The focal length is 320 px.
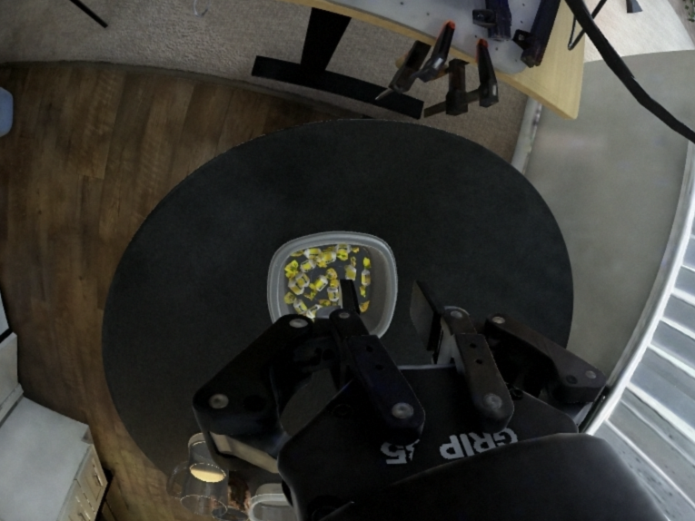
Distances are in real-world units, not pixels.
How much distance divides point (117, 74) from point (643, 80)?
190.5cm

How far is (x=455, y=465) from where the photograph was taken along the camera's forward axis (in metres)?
0.04

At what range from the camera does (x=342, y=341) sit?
104 mm

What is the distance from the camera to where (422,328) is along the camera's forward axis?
0.15 m

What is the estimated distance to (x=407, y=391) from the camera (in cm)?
7.7

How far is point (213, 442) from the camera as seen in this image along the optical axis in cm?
7.3

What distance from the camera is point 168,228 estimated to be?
40.1cm

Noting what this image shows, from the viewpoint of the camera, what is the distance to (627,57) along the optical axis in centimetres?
65.7

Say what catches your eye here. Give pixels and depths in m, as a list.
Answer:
- clear mug (209, 492): 0.400 m

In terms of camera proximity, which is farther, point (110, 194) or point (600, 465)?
point (110, 194)

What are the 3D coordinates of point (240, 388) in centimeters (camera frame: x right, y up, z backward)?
(-3.0, -3.5, -7.9)

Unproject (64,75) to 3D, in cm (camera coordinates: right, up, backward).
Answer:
(-117.1, 76.4, -77.3)

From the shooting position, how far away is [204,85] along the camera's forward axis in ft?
3.13

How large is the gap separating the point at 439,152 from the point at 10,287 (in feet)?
6.37

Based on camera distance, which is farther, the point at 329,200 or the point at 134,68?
the point at 134,68

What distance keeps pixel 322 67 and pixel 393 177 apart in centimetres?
59.0

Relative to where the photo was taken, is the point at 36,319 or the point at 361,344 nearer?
the point at 361,344

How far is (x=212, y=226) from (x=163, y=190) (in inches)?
32.68
